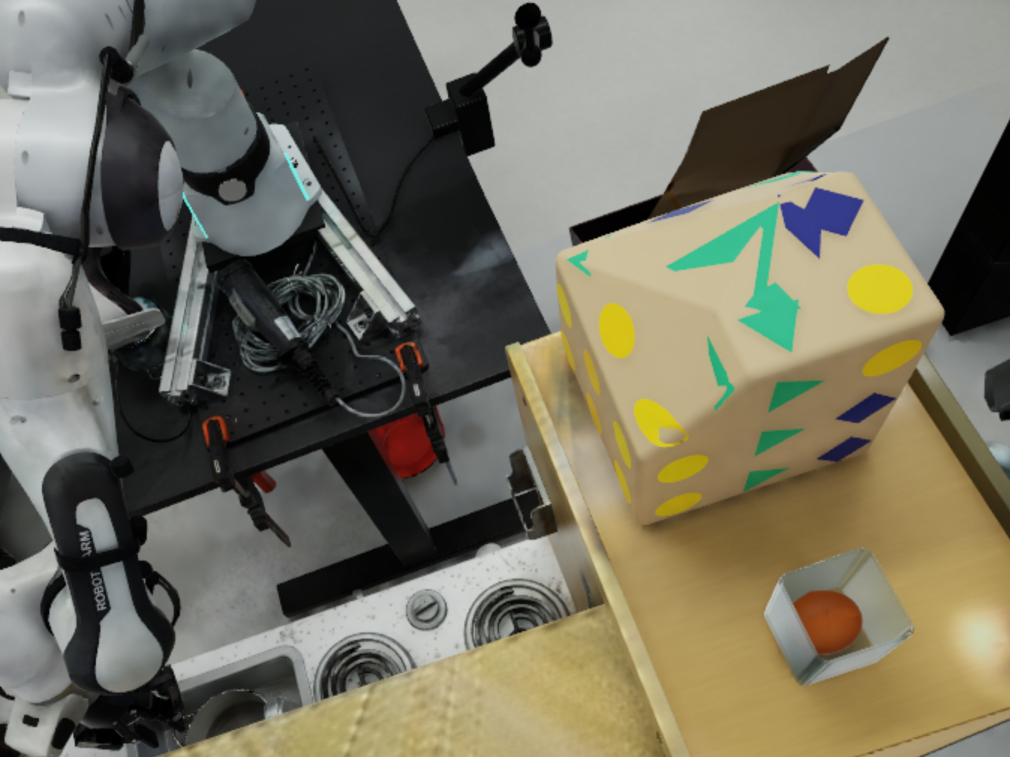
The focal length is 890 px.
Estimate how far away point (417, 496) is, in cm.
183.8
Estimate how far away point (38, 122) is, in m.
0.66
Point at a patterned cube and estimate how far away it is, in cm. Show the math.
Location: (805, 285)
Endpoints: (583, 393), (924, 280)
Size in the image = √((924 - 583)² + (393 - 280)²) = 359 px
Real size ≈ 22.5 cm
Depth = focal length · real size / size in the image = 890 · 22.5 / 359 = 55.8 cm
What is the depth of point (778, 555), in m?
0.64
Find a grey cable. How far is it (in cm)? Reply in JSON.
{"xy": [304, 282], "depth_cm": 116.3}
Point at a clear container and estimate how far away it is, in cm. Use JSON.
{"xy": [871, 595], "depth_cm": 56.8}
